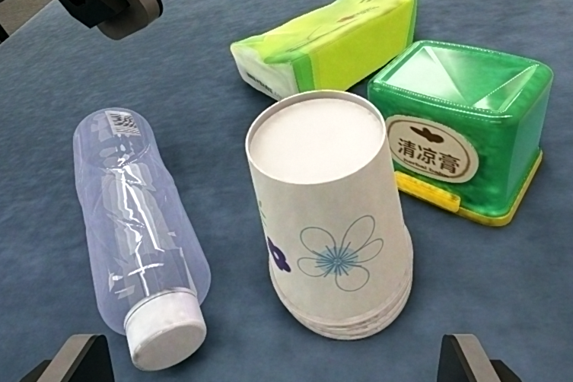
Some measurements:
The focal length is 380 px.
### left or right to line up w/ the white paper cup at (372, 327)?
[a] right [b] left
a

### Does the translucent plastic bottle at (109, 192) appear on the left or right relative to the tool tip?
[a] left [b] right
a

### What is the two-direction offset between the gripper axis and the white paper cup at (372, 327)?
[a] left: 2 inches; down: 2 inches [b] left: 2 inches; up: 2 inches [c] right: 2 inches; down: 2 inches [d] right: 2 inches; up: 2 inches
c

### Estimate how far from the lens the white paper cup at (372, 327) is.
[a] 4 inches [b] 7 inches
b

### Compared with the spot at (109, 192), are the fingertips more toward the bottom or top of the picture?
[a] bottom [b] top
a

